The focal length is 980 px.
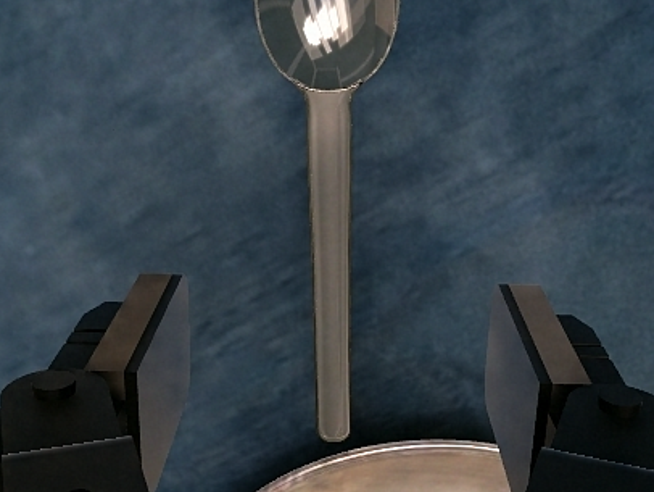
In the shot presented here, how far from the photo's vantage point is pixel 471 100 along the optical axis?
0.217m

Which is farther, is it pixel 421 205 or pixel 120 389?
pixel 421 205

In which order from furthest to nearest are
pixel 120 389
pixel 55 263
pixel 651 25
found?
1. pixel 55 263
2. pixel 651 25
3. pixel 120 389

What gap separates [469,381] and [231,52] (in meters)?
0.098

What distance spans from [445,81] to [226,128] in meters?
0.050

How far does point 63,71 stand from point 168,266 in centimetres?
5.0

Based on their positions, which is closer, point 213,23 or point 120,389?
point 120,389

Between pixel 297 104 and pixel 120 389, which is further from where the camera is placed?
pixel 297 104

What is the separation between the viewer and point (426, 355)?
0.238 m

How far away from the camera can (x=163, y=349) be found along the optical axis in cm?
13.8

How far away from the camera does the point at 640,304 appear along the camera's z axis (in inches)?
9.16

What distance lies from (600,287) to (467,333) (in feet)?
0.109

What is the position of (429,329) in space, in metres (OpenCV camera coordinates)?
(0.025, 0.020, 0.236)

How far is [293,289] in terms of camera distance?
0.765ft

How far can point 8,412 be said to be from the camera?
0.109 metres

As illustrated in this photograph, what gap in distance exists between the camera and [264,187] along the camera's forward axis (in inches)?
8.85

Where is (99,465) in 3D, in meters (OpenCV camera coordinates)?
(-0.021, 0.020, 0.090)

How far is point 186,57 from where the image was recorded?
215 millimetres

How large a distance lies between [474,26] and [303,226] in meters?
0.059

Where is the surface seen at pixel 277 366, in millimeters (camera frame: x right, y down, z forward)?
(-12, 30, 240)

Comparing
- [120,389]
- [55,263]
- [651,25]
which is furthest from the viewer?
[55,263]

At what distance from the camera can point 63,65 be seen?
216 millimetres

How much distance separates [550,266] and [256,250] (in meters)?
0.069
